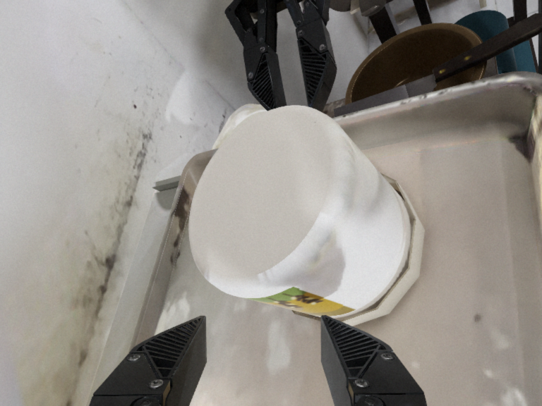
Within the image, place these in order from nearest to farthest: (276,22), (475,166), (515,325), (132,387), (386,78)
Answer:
(132,387), (515,325), (475,166), (276,22), (386,78)

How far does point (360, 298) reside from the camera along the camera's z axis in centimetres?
24.8

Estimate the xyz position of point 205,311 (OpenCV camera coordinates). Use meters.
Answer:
(-0.084, 0.138, 0.414)

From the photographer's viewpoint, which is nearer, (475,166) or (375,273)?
(375,273)

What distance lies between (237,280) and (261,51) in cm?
20.6

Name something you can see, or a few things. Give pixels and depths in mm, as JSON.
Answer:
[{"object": "large white bucket", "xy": [300, 252], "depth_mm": 186}]

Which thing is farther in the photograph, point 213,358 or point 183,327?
point 213,358

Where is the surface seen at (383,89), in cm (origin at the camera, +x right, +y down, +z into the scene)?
(18.5, -18.8, 53.7)

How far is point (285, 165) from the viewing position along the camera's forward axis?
21.9cm

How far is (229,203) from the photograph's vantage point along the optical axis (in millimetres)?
241

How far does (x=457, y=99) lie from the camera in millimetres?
288

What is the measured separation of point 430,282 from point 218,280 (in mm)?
176

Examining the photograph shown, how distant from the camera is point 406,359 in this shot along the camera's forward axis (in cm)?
25.9

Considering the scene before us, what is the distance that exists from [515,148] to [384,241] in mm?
147

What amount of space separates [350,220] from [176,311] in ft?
1.118

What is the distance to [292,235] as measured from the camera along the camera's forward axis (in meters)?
0.193

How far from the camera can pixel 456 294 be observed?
0.255 metres

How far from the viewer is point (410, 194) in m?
0.308
